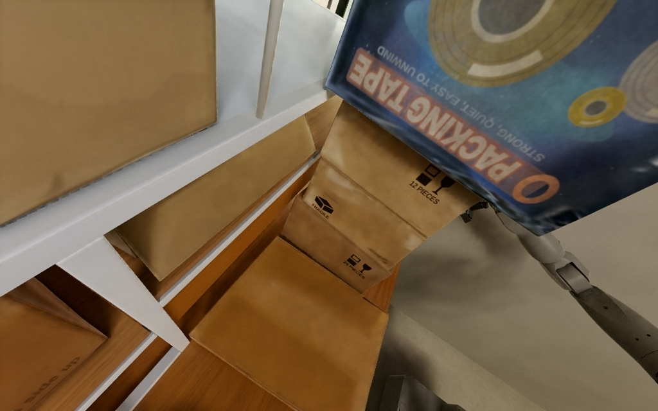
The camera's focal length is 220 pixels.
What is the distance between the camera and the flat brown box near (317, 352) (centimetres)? 56.9cm
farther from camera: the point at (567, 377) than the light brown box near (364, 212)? yes
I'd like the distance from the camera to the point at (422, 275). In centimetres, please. 152.7cm
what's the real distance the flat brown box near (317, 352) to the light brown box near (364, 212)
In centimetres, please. 38.1cm
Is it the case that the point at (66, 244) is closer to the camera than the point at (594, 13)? yes
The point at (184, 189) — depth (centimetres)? 27.6cm
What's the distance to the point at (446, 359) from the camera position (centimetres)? 180.6cm
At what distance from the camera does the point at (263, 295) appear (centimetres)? 59.9cm
